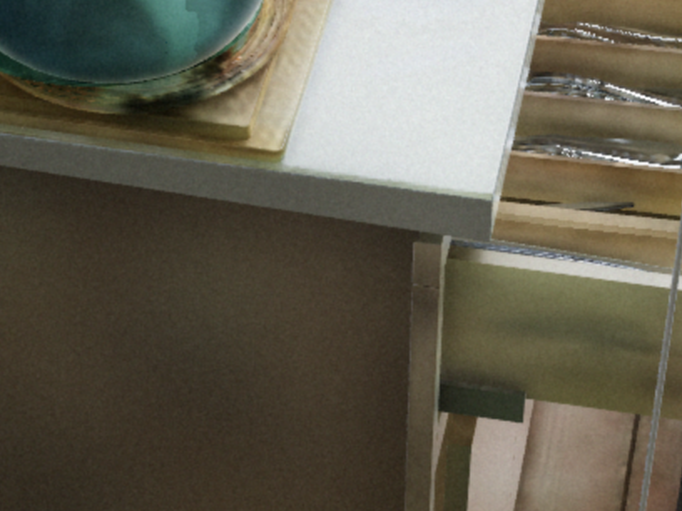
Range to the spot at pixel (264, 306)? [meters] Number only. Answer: 1.59
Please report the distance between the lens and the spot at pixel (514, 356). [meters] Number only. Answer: 1.63
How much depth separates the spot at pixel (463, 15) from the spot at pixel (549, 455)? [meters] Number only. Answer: 0.93
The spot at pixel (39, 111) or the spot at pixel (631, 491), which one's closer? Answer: spot at pixel (39, 111)
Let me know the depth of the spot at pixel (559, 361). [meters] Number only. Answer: 1.63
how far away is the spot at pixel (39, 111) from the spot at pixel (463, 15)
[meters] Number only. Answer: 0.29
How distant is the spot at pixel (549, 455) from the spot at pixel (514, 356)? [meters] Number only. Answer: 0.93
